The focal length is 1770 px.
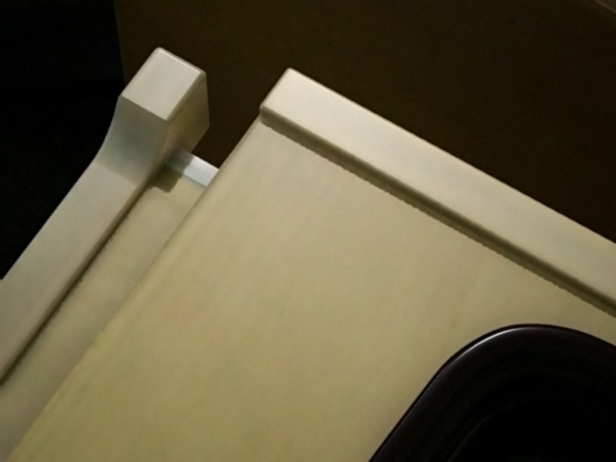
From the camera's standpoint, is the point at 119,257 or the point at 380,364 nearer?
the point at 380,364

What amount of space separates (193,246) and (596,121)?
20.1cm

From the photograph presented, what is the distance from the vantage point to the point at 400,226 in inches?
20.10

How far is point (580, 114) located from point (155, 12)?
237mm

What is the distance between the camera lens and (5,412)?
0.526 meters

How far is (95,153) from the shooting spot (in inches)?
53.15

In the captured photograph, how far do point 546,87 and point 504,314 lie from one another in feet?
0.563

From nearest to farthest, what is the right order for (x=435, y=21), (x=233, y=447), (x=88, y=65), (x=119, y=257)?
(x=233, y=447), (x=119, y=257), (x=435, y=21), (x=88, y=65)

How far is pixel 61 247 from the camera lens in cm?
54.6

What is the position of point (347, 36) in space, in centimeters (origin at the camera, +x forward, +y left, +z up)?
(71.0, -1.6, 7.8)

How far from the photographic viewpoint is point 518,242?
50.4cm

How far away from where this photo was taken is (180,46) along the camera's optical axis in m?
0.817

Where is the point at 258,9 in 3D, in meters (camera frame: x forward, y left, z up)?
(0.740, 0.021, 0.092)

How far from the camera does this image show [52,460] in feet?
1.569

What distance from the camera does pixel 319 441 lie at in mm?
481

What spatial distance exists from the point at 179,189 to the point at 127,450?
108 mm

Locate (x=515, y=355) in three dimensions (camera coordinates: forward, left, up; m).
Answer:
(0.447, -0.052, -0.031)

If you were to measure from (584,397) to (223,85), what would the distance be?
0.399m

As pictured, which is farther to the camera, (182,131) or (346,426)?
(182,131)

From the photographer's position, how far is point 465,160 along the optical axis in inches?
28.74

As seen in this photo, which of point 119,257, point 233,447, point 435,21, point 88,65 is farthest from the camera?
point 88,65

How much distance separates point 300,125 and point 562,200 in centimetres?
21.4

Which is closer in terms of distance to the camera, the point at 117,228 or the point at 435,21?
the point at 117,228
